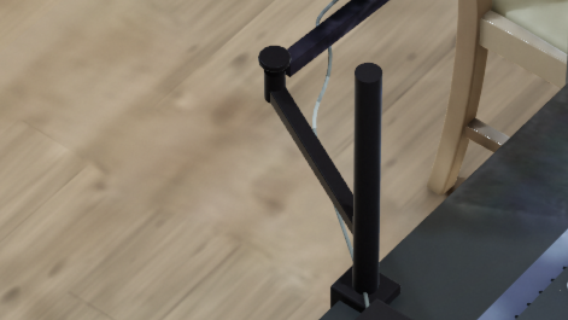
lens-to-point at (194,145) distance	5.62 m.
the point at (236,65) or the point at (455,277) nearer camera	The point at (455,277).
the point at (177,74) depth value	5.73 m.
measured depth of the point at (532,15)	5.17 m.
the point at (302,263) ↔ the point at (455,277) distance	1.09 m.
